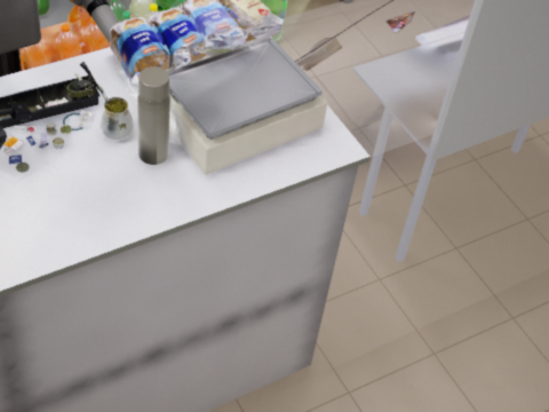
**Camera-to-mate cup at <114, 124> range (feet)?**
7.6 ft

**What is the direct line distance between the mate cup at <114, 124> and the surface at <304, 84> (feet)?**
1.6 ft

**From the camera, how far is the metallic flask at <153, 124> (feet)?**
7.3 ft

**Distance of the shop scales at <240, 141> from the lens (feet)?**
7.6 ft

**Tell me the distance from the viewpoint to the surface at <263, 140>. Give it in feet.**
7.7 ft

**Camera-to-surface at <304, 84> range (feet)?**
7.9 ft

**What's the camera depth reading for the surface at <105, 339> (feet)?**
8.0 ft

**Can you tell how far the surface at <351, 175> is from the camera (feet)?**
8.1 ft

